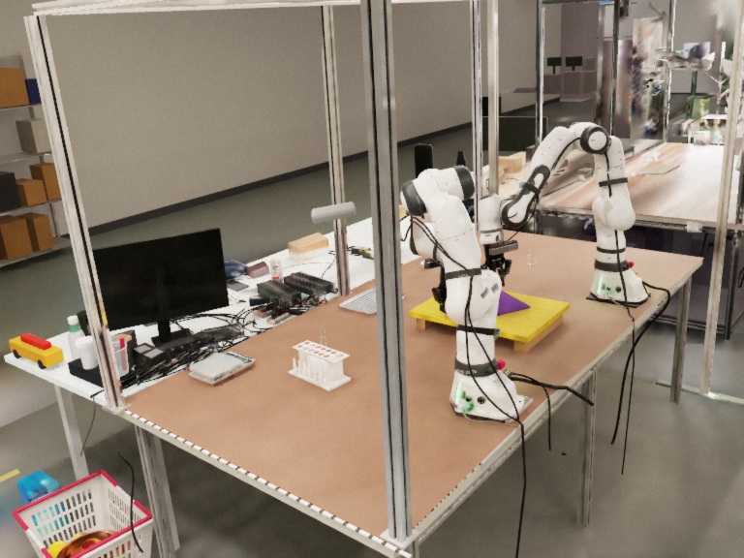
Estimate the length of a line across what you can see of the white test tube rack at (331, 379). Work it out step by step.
Actual size: about 13.4 cm
Edges: (314, 384), (327, 347)
Apparent size = sqrt((327 - 314)^2 + (384 - 347)^2) = 39 px
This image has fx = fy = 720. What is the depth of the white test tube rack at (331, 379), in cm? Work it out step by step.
Distance = focal length * actual size / apparent size = 720 * 13.4 / 39 = 247.4 cm
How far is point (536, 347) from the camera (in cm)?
255.4
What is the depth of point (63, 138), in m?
2.040
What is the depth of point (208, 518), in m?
2.906
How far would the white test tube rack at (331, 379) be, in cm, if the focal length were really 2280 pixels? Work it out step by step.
Distance = focal length * actual size / apparent size = 2280 * 13.4 / 39 = 783.4 cm
